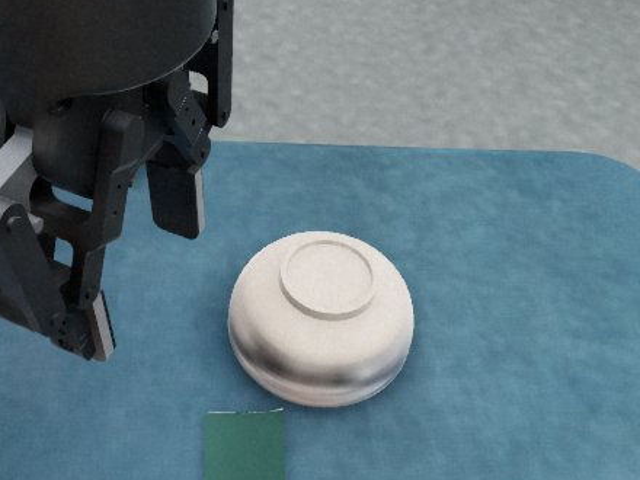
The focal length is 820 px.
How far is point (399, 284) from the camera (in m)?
0.502
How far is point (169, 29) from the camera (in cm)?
21.9
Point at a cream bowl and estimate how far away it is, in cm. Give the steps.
Pixel: (312, 284)
Opposite edges: (228, 319), (412, 319)
Apparent size = 412 − 228 = 184 px
True size ≈ 11.0 cm
Distance = focal length × true size / apparent size = 820 × 11.0 / 184 = 49.0 cm
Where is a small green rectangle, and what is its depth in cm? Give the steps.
Pixel: (240, 479)
Opposite edges: (205, 463), (284, 463)
Apparent size = 284 − 205 = 79 px
True size ≈ 4.4 cm
Distance = focal length × true size / apparent size = 820 × 4.4 / 79 = 45.7 cm
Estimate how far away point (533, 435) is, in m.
0.488
